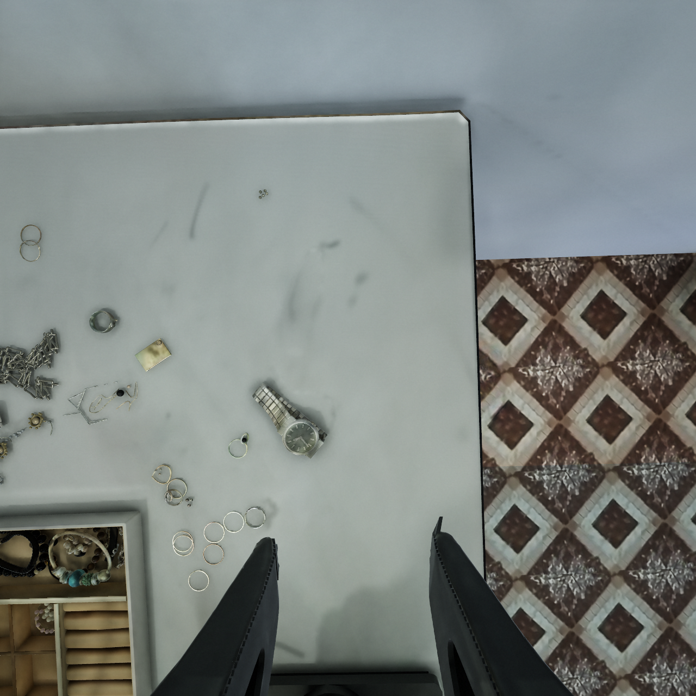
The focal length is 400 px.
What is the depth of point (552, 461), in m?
1.108
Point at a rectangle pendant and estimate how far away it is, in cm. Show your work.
Pixel: (147, 363)
Edge pixels: (140, 363), (165, 346)
Size in the image = √((165 − 140)² + (363 − 346)²) = 30 px
True size ≈ 2.9 cm
Distance = focal length × true size / size in the image = 400 × 2.9 / 30 = 38.7 cm
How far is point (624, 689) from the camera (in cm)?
111.1
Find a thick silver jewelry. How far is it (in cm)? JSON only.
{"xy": [50, 341], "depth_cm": 37.0}
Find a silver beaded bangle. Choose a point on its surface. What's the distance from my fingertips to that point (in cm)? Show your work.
Where the fingertips would meet: pixel (354, 552), depth ≈ 9.3 cm
Silver beaded bangle: pixel (95, 578), depth ≈ 35.5 cm
Ahead = object depth − fingertip depth = 35.5 − 9.3 = 26.2 cm
Right of the fingertips ≈ -22.8 cm
Down from the fingertips ≈ 15.9 cm
Total distance = √(ahead² + right² + down²) = √(26.2² + (-22.8)² + 15.9²) = 38.2 cm
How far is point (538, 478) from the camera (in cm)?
111.0
